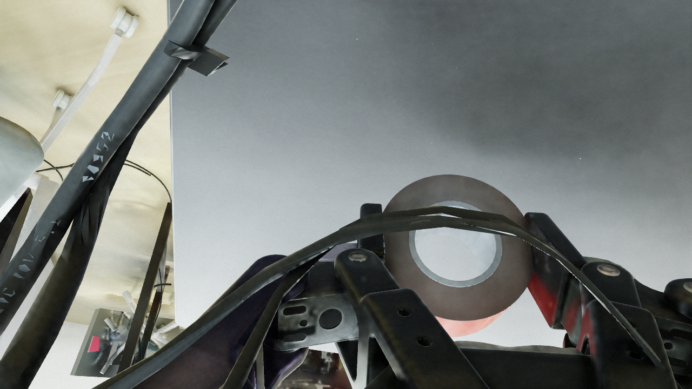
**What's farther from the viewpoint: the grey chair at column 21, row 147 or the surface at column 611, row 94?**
grey chair at column 21, row 147

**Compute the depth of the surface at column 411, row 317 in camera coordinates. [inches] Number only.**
3.7

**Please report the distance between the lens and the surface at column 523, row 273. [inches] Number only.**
6.0

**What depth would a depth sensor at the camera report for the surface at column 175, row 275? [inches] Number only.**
18.9

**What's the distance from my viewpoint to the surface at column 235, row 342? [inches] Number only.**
3.6

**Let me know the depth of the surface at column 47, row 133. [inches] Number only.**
43.0

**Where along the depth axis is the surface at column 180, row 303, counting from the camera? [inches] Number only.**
22.5

